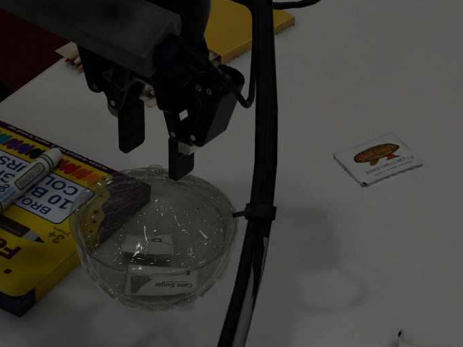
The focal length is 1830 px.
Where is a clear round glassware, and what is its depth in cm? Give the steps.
Location: (124, 219)
Opposite edges: (75, 199), (230, 245)
Size in the image = √((230 − 75)² + (245 − 199)²) = 162 px
Real size ≈ 12.4 cm
Depth = focal length × real size ÷ size in the image = 1830 × 12.4 ÷ 162 = 140.1 cm
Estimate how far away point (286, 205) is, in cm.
146.4
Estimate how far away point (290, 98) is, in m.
1.578
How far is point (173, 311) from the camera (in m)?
1.366
